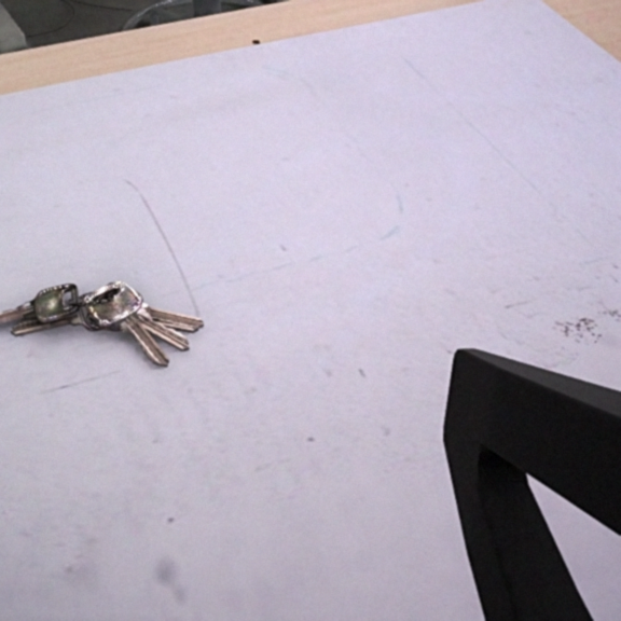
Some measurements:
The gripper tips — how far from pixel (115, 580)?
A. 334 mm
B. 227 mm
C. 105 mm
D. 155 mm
B. 227 mm
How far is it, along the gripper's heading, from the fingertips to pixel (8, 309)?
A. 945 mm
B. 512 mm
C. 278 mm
C. 278 mm
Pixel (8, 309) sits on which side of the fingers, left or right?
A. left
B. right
A. left
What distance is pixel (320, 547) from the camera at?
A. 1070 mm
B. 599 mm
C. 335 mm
C. 335 mm
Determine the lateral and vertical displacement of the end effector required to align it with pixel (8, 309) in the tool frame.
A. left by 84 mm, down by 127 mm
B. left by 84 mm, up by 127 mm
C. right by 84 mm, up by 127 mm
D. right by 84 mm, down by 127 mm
A. left by 84 mm, down by 127 mm
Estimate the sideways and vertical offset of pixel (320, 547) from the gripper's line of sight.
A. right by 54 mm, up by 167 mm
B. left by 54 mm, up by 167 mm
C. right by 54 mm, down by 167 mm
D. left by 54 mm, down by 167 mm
C. right by 54 mm, down by 167 mm
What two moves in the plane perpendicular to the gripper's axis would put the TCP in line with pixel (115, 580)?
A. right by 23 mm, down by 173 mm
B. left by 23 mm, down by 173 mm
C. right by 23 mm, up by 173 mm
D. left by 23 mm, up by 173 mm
B. left by 23 mm, down by 173 mm
